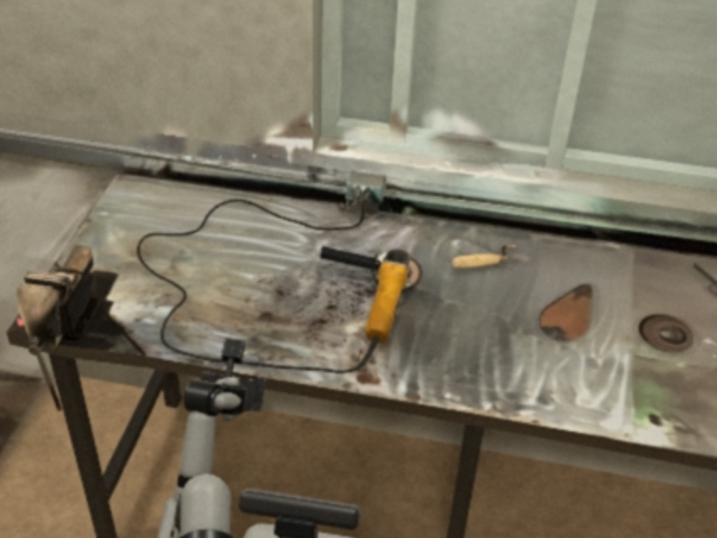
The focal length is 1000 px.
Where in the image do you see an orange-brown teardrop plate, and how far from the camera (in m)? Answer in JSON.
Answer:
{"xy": [558, 322], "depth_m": 2.420}

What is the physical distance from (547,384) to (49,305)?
1.130 metres

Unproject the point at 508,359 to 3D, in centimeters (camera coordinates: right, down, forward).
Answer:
(34.9, 21.2, 232.3)

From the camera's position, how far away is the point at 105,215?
2686mm

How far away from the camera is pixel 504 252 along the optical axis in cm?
259.7

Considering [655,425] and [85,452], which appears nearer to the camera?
[655,425]

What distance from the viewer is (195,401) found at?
1.858m

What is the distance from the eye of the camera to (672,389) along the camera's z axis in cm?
226.7

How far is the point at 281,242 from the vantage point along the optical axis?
2.623 m

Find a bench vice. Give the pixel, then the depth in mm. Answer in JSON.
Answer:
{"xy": [70, 308], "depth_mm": 2295}

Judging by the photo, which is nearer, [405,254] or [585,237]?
[405,254]

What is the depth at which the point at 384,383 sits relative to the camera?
225.3cm

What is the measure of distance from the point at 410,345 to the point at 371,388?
167 millimetres

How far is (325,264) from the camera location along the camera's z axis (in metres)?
2.561

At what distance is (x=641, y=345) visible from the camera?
2.372m

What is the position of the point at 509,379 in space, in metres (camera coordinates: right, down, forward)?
(0.346, 0.254, 2.274)

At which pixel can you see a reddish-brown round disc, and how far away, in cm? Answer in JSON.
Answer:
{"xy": [675, 330], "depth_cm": 240.9}

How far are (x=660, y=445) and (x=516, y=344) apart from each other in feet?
1.338

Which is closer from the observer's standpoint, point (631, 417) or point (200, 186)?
point (631, 417)

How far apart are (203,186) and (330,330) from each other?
0.674m

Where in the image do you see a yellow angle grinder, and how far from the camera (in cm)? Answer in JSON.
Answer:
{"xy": [393, 266], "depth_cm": 242.2}
